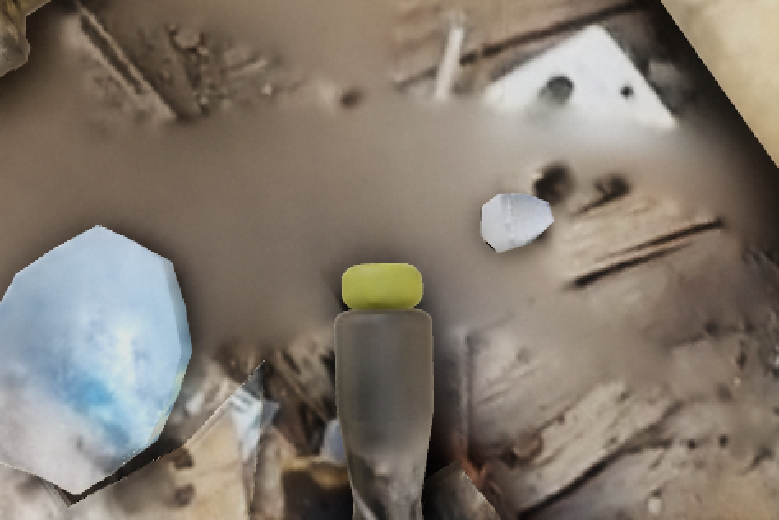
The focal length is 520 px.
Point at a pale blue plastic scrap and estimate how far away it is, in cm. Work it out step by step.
Location: (73, 384)
Opposite edges: (26, 470), (144, 246)
Size in pixels = sqrt((144 - 26)**2 + (470 - 246)**2) = 253 px
Real size ~ 7.1 cm
Distance = focal length * real size / size in pixels = 520 * 7.1 / 253 = 14.6 cm
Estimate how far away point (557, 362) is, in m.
0.166
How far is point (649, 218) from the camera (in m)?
0.174
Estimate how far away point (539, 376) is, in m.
0.165
